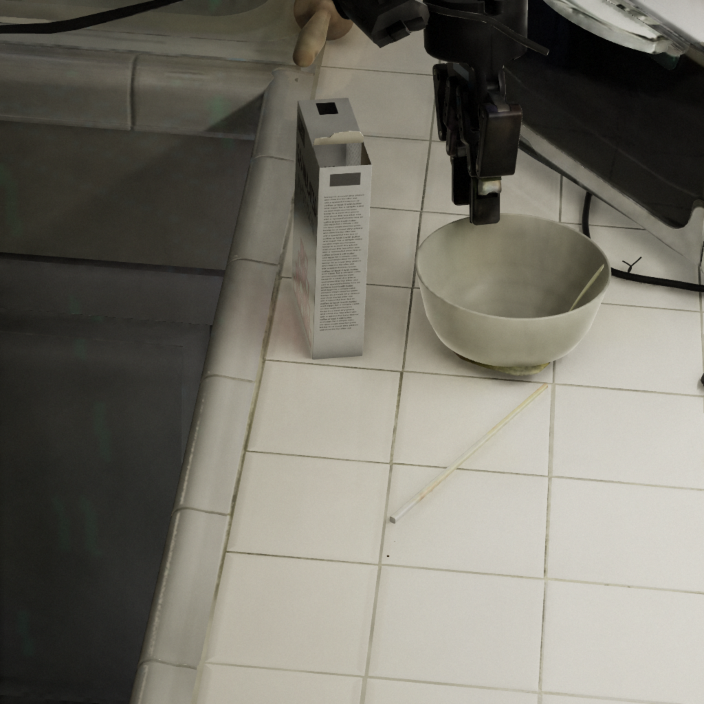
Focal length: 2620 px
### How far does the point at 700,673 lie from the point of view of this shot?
approx. 5.5 ft

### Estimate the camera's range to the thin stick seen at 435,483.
approx. 6.0 ft

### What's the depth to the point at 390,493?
approx. 5.9 ft

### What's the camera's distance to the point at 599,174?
approx. 6.8 ft

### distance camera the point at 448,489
approx. 6.0 ft

